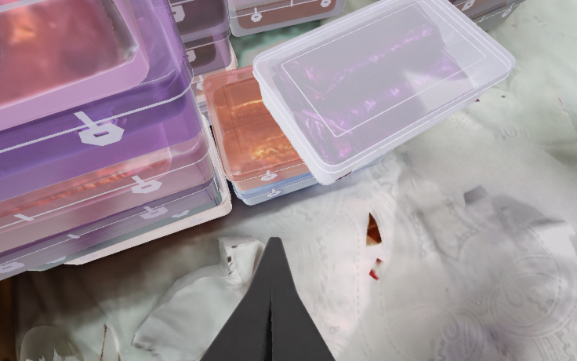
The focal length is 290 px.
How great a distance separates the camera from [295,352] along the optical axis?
0.226 ft

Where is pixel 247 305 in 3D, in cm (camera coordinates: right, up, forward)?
(-1.2, -3.6, 8.3)

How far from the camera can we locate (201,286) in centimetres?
22.1

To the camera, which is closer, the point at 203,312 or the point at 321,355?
the point at 321,355

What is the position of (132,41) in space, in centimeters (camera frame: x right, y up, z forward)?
(-4.0, 3.6, 7.5)

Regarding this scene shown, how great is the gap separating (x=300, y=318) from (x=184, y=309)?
17.5cm

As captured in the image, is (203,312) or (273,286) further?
(203,312)

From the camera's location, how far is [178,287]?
22.7cm

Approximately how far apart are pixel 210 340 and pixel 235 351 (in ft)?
0.556

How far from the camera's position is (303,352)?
2.71 inches

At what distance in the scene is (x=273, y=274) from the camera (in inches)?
3.79

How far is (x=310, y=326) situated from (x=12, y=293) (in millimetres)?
310

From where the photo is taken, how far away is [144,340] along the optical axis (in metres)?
0.231

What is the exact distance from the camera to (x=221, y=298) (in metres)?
0.215

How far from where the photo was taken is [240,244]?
0.219 m

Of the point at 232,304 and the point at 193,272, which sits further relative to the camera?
the point at 193,272

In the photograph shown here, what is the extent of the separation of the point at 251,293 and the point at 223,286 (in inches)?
5.49
